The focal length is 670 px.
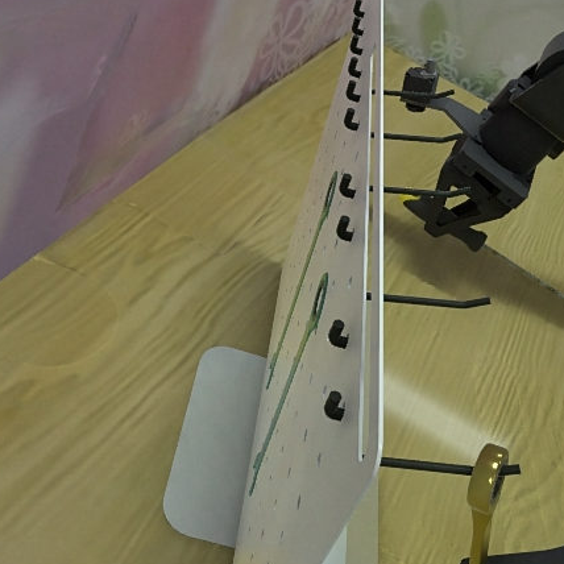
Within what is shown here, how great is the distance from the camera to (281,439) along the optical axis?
30.2 centimetres

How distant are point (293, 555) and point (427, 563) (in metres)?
0.26

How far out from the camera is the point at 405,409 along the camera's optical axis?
510 mm

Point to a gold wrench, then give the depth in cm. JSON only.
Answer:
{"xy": [489, 488], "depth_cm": 20.8}

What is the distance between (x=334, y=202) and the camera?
12.50 inches

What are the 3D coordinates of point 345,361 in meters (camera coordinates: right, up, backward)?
(0.019, -0.023, -0.194)

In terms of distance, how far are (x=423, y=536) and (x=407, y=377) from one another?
133 millimetres

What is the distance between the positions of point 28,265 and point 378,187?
359 mm

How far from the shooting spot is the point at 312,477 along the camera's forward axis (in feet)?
0.66

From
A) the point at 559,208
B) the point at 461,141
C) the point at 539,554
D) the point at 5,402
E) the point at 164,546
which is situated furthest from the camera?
the point at 559,208

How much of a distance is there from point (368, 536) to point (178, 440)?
0.441 ft

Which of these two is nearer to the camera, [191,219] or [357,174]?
[357,174]

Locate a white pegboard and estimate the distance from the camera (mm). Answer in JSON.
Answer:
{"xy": [302, 526], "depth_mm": 200}

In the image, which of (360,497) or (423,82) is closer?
(360,497)

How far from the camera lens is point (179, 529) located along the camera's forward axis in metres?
0.39

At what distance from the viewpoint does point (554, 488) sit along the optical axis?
50.1 cm

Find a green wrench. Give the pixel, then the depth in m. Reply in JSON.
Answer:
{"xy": [260, 456], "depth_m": 0.369}

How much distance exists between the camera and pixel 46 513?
0.37 meters

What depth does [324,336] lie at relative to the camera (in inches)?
9.68

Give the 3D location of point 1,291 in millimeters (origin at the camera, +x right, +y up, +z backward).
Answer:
(-196, -7, -470)
